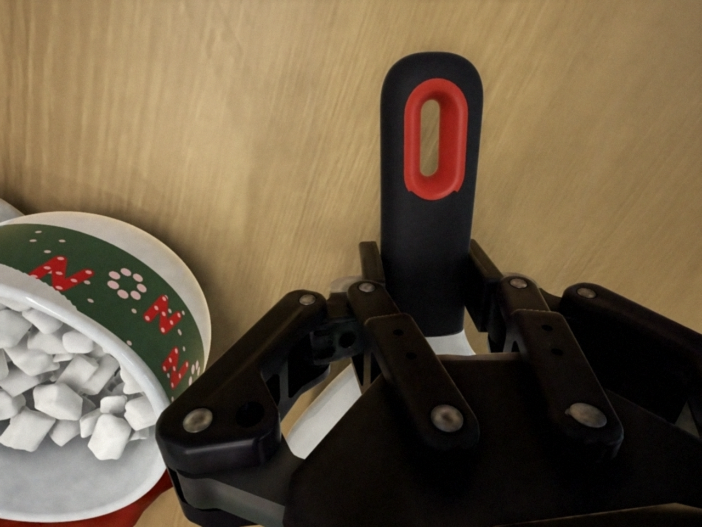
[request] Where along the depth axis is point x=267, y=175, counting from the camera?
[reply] about 198 mm
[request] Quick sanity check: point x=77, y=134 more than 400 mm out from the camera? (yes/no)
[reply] no
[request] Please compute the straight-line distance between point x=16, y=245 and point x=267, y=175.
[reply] about 102 mm
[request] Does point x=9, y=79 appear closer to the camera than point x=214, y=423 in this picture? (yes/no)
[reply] no
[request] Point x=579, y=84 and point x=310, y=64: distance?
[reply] about 123 mm
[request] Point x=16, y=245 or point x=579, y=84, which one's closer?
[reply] point x=16, y=245
